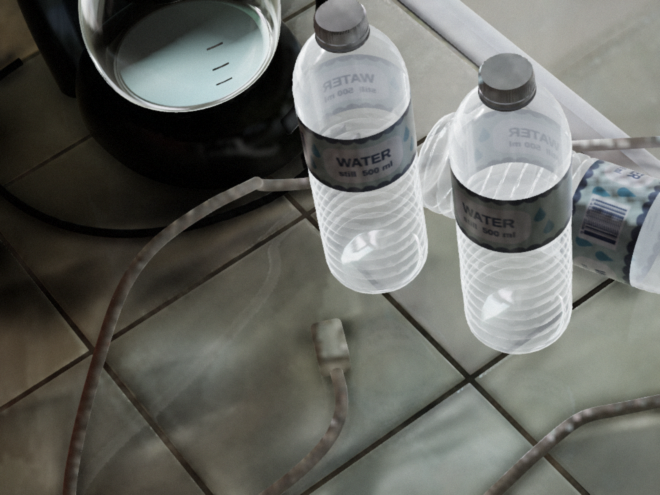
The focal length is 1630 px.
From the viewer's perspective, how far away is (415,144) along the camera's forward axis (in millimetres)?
879

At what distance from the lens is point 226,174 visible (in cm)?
100.4

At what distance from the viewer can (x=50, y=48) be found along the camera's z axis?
3.397 ft

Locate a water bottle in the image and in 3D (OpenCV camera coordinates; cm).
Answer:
(529, 259), at (10.3, 0.6, 83.9)

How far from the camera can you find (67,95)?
1.081 meters

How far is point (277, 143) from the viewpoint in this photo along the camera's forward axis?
100.3 cm

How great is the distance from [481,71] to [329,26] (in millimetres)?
83

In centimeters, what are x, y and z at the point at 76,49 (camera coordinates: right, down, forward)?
(-16.6, -12.9, 106.7)

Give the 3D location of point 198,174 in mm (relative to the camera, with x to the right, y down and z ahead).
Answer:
(-81, -45, 1004)

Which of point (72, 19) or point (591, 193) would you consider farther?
point (72, 19)

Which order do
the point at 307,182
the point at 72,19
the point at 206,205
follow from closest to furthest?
the point at 206,205 → the point at 307,182 → the point at 72,19

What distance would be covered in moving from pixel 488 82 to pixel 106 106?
32.8cm

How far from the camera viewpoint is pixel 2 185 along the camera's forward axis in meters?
1.034

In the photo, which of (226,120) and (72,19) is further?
(72,19)

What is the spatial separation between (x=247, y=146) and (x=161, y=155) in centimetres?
5.4

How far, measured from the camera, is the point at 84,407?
2.923ft

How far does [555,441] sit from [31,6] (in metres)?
0.414

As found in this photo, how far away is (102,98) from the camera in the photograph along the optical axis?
3.350 ft

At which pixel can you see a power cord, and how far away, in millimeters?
(223, 198), 934 millimeters
